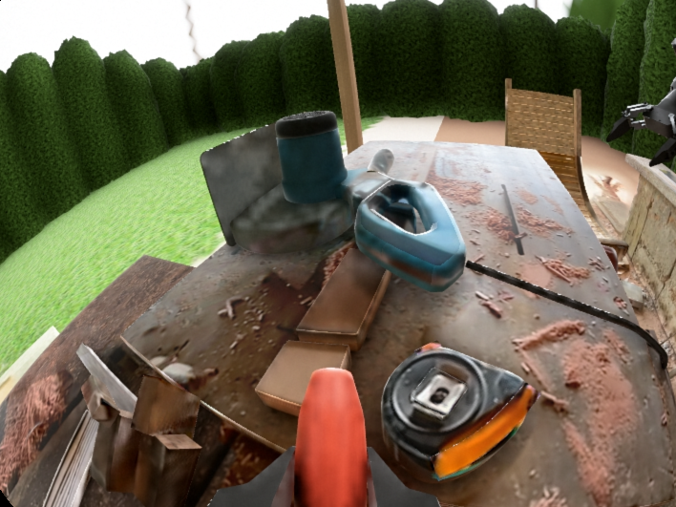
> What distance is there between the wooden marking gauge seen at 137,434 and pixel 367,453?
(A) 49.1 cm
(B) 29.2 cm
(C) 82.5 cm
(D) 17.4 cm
(D) 17.4 cm
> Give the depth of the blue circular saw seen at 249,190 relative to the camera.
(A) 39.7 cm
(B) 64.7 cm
(A) 39.7 cm
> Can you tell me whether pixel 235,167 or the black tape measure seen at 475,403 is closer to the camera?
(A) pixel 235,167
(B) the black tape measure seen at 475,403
(B) the black tape measure seen at 475,403
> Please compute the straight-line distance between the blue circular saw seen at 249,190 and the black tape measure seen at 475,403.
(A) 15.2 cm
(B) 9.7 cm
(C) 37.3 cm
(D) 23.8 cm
(C) 37.3 cm
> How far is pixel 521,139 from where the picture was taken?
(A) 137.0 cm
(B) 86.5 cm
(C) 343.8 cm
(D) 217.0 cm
(A) 137.0 cm
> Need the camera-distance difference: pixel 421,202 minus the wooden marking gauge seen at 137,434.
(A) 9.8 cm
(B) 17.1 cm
(B) 17.1 cm
